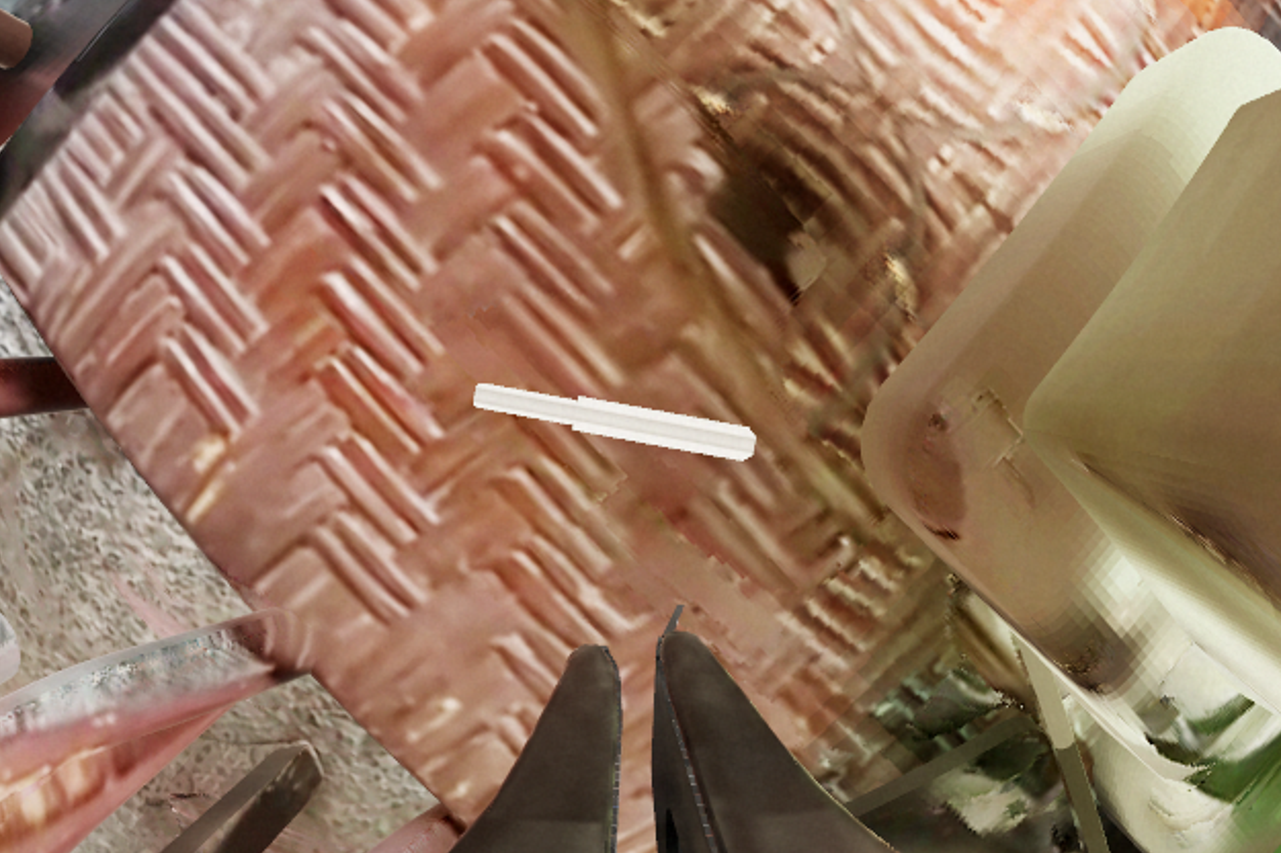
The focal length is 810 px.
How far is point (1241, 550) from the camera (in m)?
0.089
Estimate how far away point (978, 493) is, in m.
0.145
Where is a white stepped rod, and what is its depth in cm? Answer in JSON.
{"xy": [583, 411], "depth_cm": 18.6}
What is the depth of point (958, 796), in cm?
18.1
